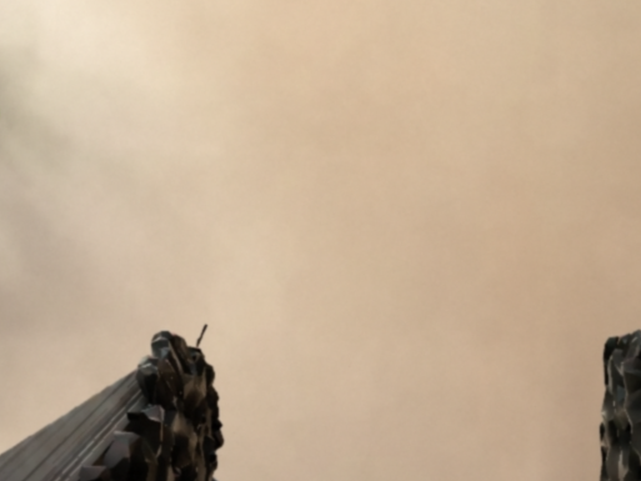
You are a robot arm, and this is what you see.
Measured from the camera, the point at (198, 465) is 98 millimetres away.
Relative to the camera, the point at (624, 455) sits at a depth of 94 millimetres.
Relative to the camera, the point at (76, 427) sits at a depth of 75 millimetres.
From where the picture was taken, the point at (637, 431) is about 90 millimetres away.
